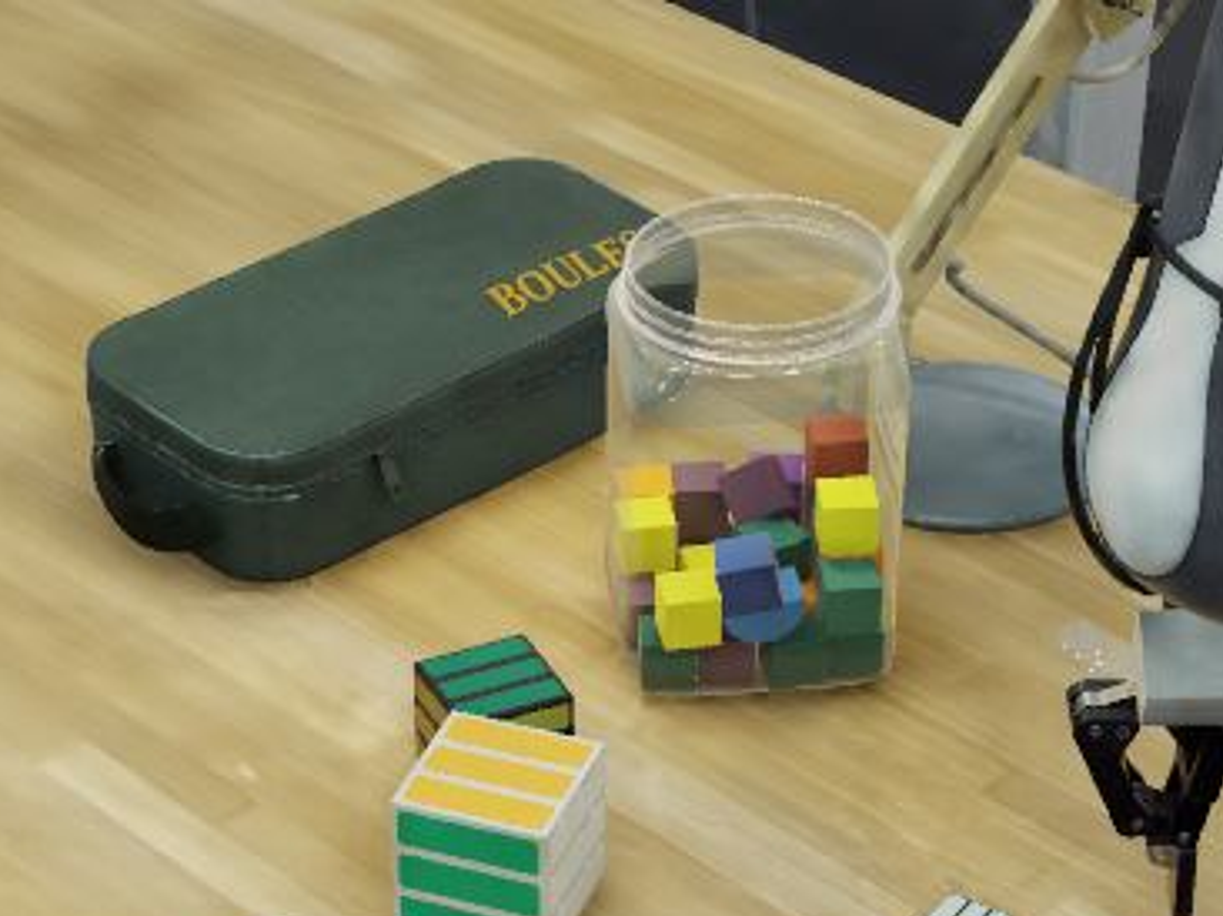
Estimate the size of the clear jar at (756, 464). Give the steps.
True span ≈ 22.3 cm
Edge pixels: (756, 194), (756, 692)
Span in the image = 692 - 194 = 498 px
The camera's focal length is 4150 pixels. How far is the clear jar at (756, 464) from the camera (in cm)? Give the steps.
Distance from the camera = focal length × true span / span in the image = 4150 × 22.3 / 498 = 185.8 cm
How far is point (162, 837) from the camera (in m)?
1.82
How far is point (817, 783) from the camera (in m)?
1.82
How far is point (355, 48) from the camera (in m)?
2.42
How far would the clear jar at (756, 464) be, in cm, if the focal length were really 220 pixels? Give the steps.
Distance from the camera = focal length × true span / span in the image = 220 × 22.3 / 498 = 9.9 cm
